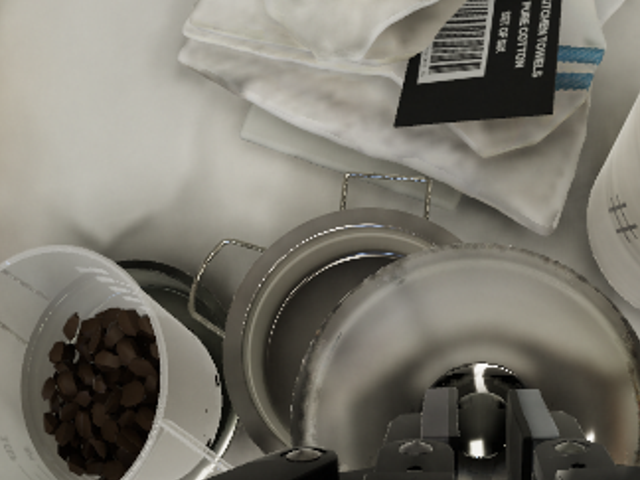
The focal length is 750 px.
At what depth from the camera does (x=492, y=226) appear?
294 millimetres

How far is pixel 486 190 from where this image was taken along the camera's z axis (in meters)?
0.28

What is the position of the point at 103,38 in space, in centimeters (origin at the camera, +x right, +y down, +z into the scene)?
(-10.9, -10.0, 35.3)

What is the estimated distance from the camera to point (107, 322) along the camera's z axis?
276mm

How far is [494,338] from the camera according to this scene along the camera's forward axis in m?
0.17

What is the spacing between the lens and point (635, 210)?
8.63 inches

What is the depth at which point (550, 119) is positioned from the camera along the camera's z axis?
10.44 inches

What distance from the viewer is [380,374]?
174mm

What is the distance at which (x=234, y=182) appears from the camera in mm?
318

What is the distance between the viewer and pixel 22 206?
1.095 ft
